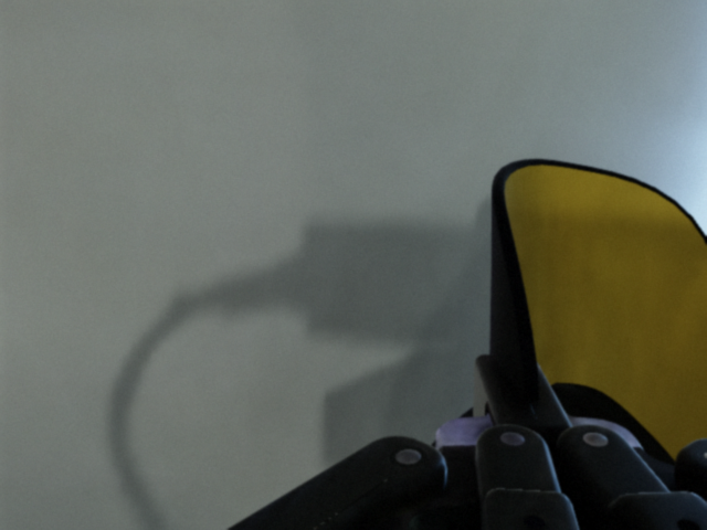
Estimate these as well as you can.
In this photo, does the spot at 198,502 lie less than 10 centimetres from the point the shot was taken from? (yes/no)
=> No.
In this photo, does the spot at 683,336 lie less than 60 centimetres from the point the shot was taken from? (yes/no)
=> Yes.
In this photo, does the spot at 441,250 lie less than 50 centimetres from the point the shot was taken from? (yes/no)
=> Yes.
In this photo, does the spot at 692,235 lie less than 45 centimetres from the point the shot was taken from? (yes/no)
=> Yes.
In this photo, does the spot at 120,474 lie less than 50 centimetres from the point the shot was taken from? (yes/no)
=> Yes.
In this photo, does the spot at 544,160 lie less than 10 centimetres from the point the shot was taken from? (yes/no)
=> No.
